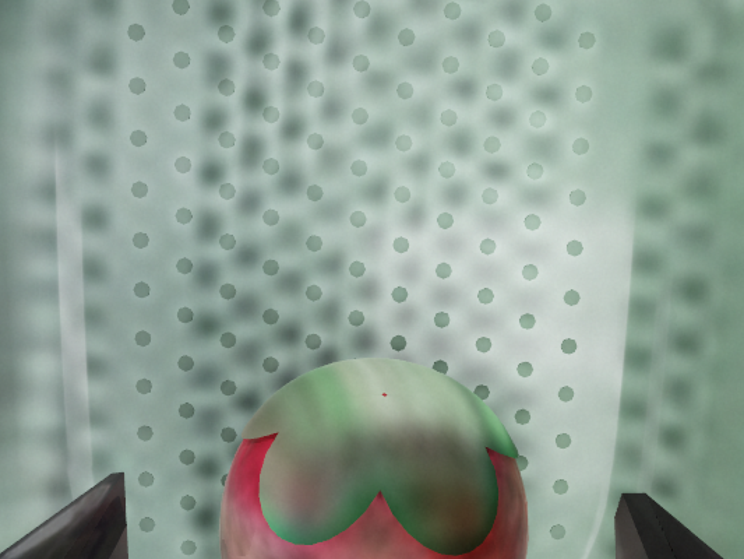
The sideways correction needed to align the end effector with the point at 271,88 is 17 millimetres to the left.
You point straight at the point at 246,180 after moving 21 millimetres to the left and 54 millimetres up.
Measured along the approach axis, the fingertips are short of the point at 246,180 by 17 millimetres.
